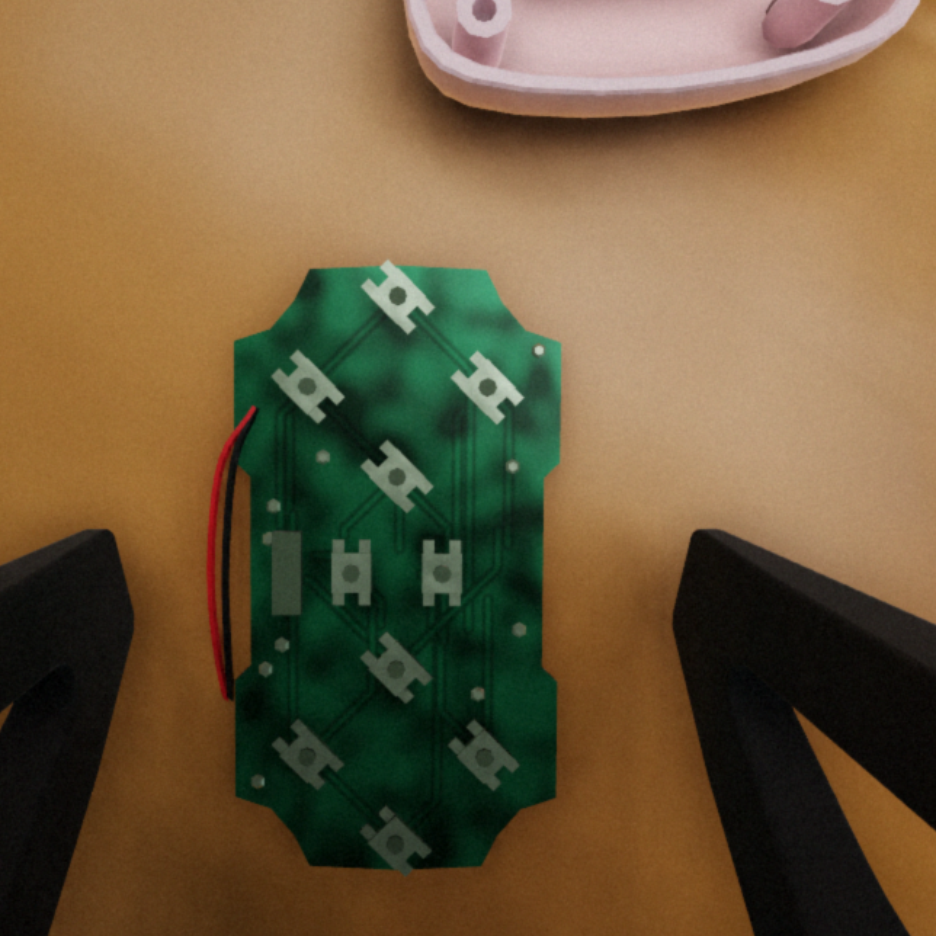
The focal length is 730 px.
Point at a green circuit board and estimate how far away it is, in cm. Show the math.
Position in the image: (377, 452)
Edge pixels: (379, 868), (386, 260)
Apparent size = √((386 − 379)² + (868 − 260)²) = 608 px
Actual size ≈ 7.4 cm
Distance from the camera = focal length × actual size / apparent size = 730 × 7.4 / 608 = 8.9 cm
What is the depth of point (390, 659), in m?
0.089
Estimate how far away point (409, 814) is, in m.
0.090
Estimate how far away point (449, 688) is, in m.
0.090
